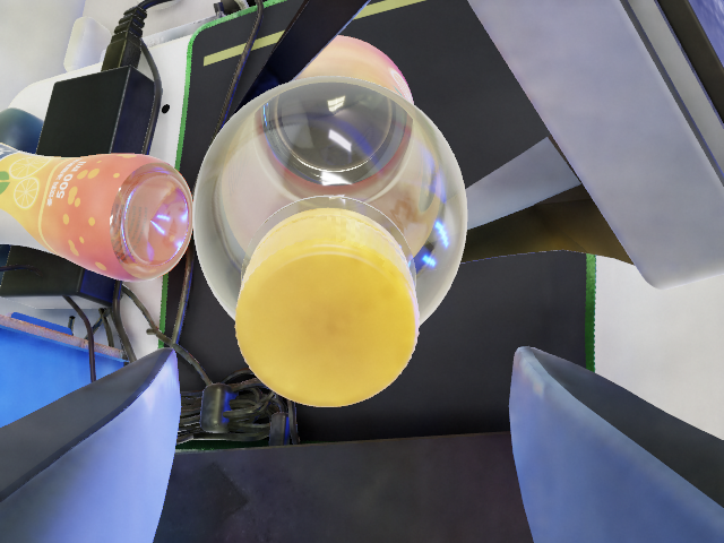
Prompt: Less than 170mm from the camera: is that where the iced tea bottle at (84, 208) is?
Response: Nope.

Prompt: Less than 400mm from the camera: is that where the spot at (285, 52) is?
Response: Yep.

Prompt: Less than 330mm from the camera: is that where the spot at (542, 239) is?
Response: Yep.

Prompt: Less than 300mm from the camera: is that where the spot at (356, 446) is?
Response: Nope.

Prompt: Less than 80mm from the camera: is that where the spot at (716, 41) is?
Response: Nope.

